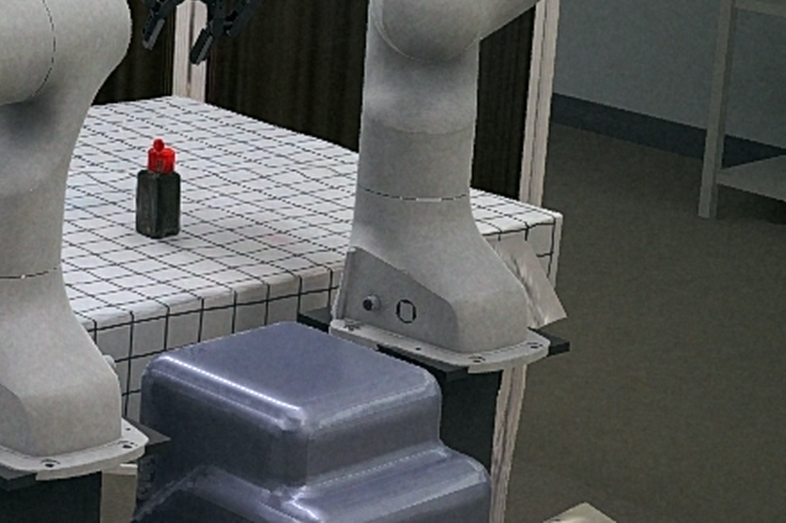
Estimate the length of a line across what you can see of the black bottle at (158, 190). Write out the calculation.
Physical span ≈ 8.8 cm
Edge pixels: (158, 158), (158, 239)
Apparent span = 239 - 158 = 81 px
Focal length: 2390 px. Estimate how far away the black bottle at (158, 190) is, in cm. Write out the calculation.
Distance = focal length · physical span / apparent span = 2390 · 8.8 / 81 = 259.7 cm
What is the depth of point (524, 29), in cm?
337.2
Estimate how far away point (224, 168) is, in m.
2.928
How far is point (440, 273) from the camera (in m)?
2.259
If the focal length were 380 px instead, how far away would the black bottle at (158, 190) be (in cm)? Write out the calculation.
Distance = focal length · physical span / apparent span = 380 · 8.8 / 81 = 41.3 cm
